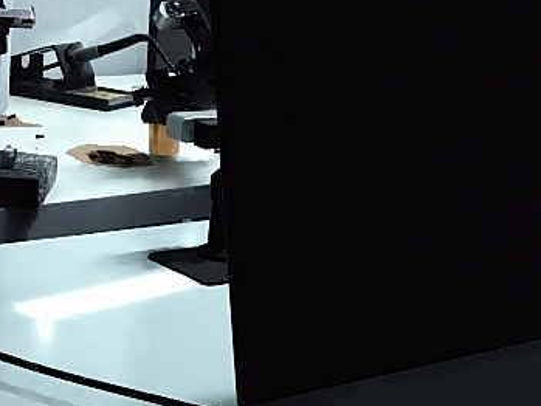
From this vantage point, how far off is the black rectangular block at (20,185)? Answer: Estimated at 1.26 m.
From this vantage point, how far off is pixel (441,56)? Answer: Estimated at 0.84 m.
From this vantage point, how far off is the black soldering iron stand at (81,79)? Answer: Estimated at 1.80 m.
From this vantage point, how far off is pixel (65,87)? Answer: Estimated at 1.78 m.
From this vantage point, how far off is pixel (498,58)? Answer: Estimated at 0.87 m.
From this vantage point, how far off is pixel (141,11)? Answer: Estimated at 2.03 m.
